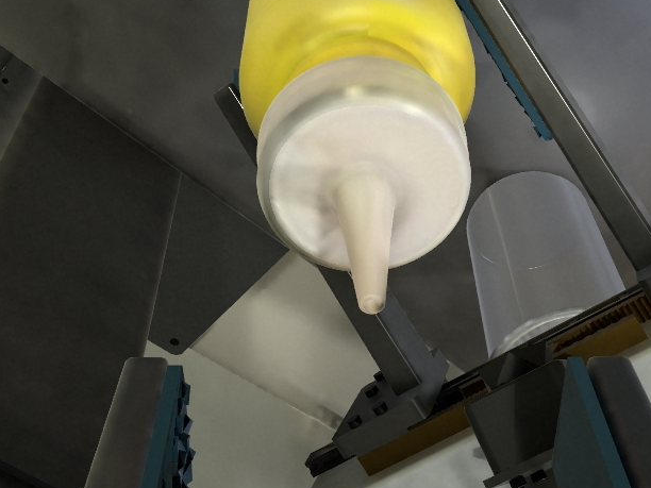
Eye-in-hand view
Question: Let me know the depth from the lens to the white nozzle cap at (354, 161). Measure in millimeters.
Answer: It's 188 mm away.

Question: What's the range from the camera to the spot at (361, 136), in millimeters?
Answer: Looks like 186 mm.

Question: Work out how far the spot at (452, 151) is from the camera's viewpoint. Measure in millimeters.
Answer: That's 188 mm.

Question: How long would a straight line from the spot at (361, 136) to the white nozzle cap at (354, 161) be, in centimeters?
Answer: Around 0.5 cm, point to point.

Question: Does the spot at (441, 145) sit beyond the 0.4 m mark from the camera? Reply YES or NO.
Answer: NO

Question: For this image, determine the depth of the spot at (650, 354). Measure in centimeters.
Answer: Somewhere near 22.7 cm.

